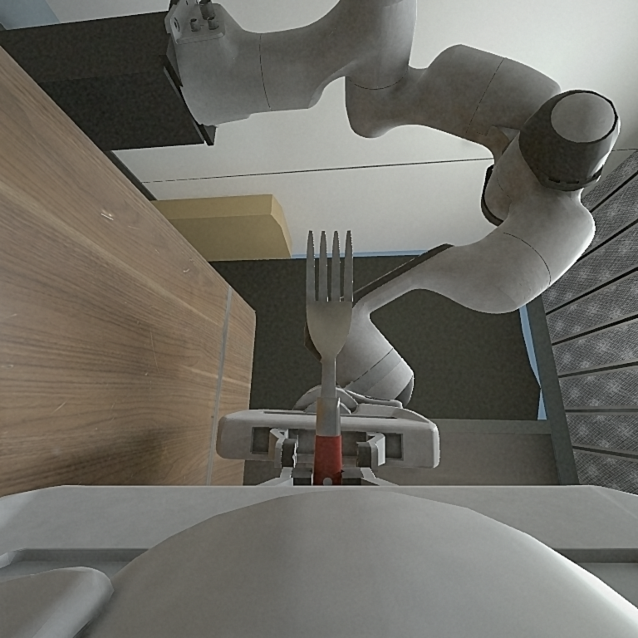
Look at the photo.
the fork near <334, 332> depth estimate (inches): 6.3
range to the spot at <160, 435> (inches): 17.9
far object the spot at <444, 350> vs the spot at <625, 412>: spot at <444, 350>
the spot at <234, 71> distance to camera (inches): 19.9
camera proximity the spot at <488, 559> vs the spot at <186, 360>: spot at <488, 559>
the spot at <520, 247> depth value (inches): 15.4
